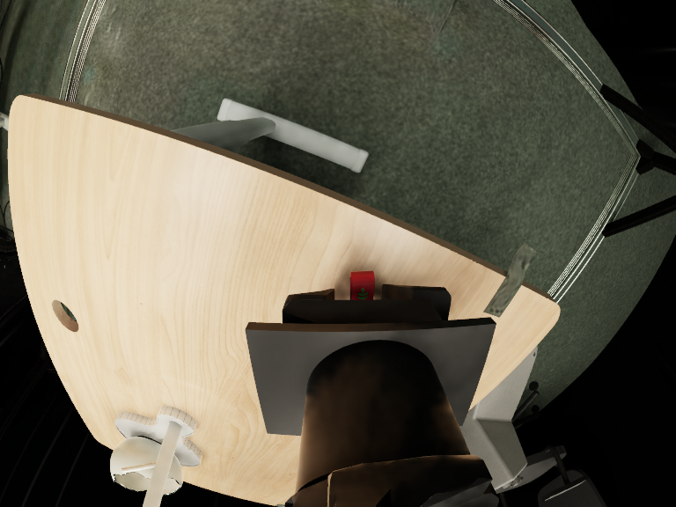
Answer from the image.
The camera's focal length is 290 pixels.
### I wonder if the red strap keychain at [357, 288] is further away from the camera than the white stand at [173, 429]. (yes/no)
No.

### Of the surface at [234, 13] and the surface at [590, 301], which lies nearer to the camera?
The surface at [234, 13].

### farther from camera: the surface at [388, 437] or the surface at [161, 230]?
The surface at [161, 230].

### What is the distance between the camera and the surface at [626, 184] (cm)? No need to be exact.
73 centimetres.

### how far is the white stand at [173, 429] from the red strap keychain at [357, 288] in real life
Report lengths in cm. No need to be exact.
33 centimetres.

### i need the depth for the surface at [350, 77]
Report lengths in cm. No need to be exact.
68 centimetres.

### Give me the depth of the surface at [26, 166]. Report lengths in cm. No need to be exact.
15 centimetres.

